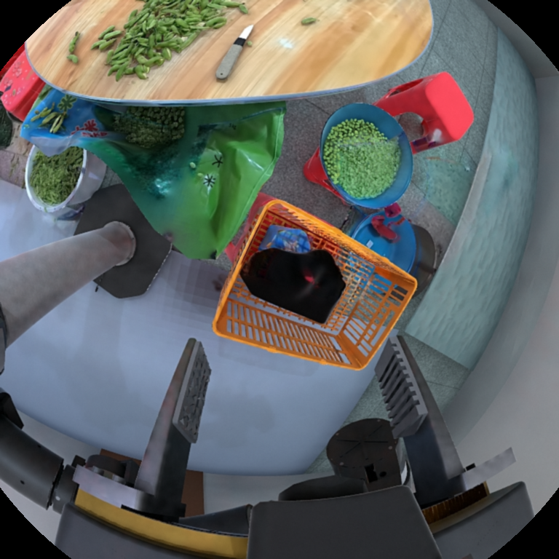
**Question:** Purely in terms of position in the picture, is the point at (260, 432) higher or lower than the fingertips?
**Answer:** lower

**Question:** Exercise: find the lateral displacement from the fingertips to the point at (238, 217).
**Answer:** left: 3.6 in

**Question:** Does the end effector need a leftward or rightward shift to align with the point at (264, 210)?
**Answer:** left

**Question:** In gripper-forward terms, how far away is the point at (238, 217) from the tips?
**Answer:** 15.6 in

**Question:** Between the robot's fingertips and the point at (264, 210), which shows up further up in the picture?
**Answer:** the point at (264, 210)

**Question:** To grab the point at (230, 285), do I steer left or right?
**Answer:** left

